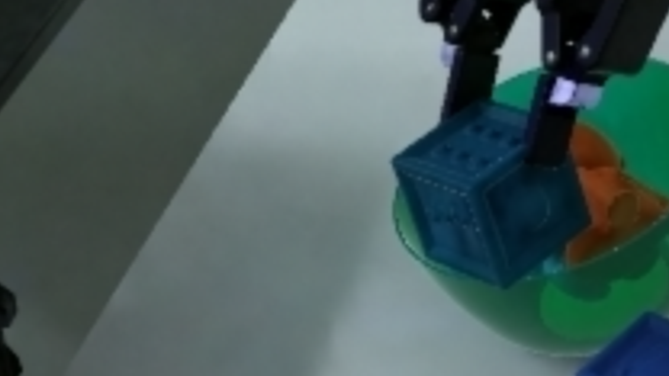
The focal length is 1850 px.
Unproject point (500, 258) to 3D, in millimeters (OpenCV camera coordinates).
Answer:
(68, 29, 770)

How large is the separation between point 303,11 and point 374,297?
11.36 inches

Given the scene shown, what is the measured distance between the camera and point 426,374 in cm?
85.9

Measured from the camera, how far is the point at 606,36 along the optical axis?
0.732 meters

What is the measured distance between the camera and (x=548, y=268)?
2.818 ft

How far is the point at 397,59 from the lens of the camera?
1.091 meters

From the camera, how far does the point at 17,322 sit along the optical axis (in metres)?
1.713

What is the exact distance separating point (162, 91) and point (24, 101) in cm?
13.1

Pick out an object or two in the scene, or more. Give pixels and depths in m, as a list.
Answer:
- dark blue cube [493, 242]: 0.765 m

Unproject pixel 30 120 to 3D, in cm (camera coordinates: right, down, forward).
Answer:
(-25.7, -5.7, 156.4)

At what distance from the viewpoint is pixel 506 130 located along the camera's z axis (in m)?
0.788

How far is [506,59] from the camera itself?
3.559 ft

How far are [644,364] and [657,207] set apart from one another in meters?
0.096

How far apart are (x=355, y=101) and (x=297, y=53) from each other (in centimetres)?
6.6

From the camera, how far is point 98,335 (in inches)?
35.23
